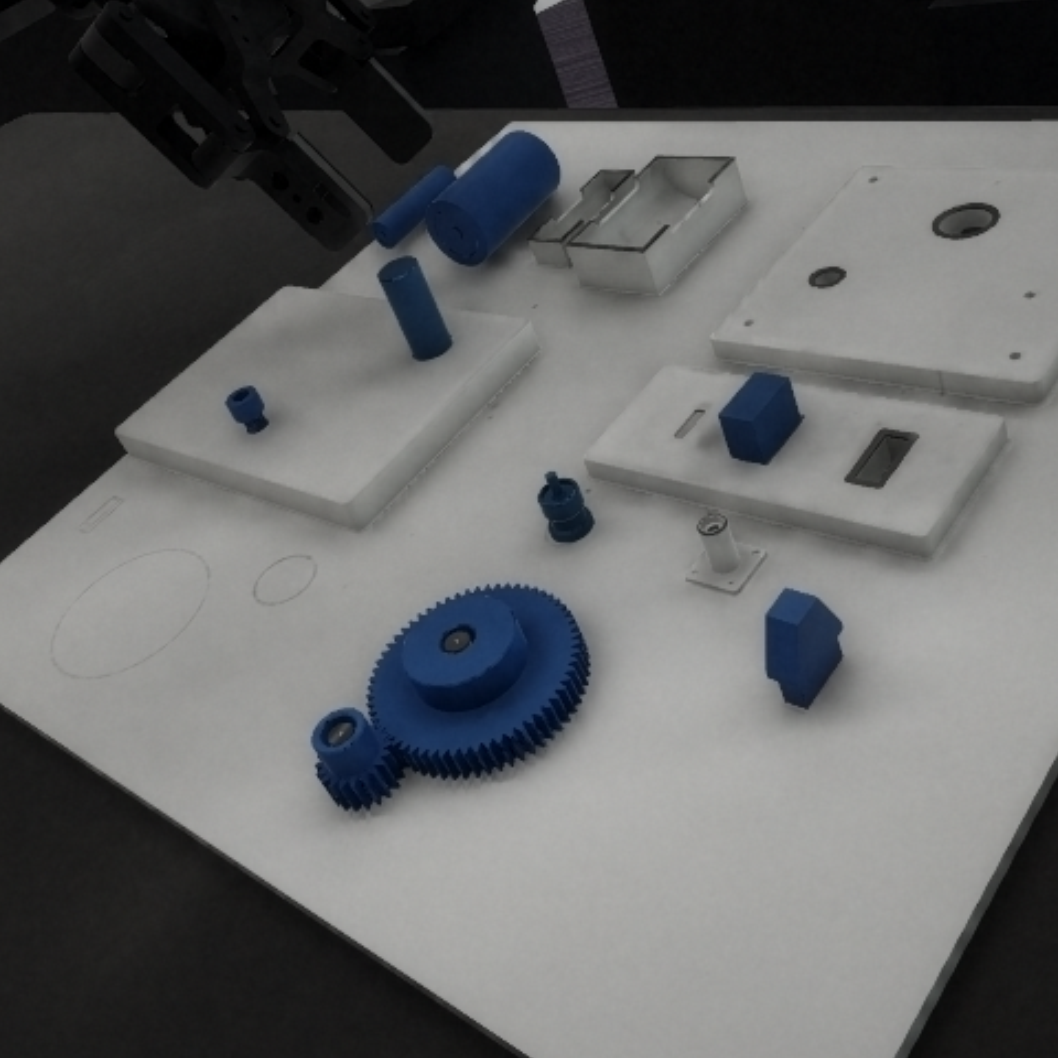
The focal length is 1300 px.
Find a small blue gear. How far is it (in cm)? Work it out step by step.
Position in the image: (342, 779)
Opposite edges: (328, 714), (381, 801)
Size in pixels = sqrt((381 - 328)**2 + (801 - 714)**2) = 102 px
Real size ~ 2.7 cm
Distance = focal length * real size / size in pixels = 1300 * 2.7 / 102 = 34.4 cm
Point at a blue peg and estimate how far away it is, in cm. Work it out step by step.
Position in the image: (430, 333)
Opposite edges: (394, 260), (435, 356)
Size in pixels = sqrt((435 - 394)**2 + (356 - 260)**2) = 104 px
Real size ~ 3.9 cm
Distance = focal length * real size / size in pixels = 1300 * 3.9 / 104 = 48.8 cm
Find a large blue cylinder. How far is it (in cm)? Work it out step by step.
Position in the image: (521, 181)
Opposite edges: (440, 249), (546, 143)
Size in pixels = sqrt((546 - 440)**2 + (249 - 143)**2) = 150 px
Real size ~ 6.6 cm
Distance = focal length * real size / size in pixels = 1300 * 6.6 / 150 = 57.2 cm
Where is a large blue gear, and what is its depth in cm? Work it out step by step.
Position in the image: (488, 708)
Opposite edges: (387, 736), (577, 622)
Size in pixels = sqrt((577 - 387)**2 + (736 - 622)**2) = 222 px
Real size ~ 6.0 cm
Distance = focal length * real size / size in pixels = 1300 * 6.0 / 222 = 35.1 cm
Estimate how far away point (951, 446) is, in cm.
35.7
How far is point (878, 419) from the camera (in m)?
0.376
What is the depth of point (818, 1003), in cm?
26.0
